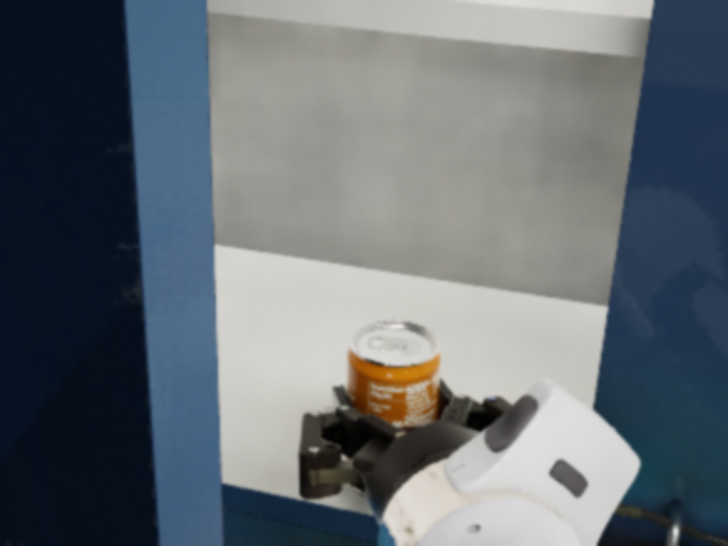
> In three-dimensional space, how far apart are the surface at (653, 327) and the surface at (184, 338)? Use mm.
~329 mm
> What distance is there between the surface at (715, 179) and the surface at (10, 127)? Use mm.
~325 mm
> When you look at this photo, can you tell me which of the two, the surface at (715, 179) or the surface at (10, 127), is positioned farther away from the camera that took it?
the surface at (715, 179)
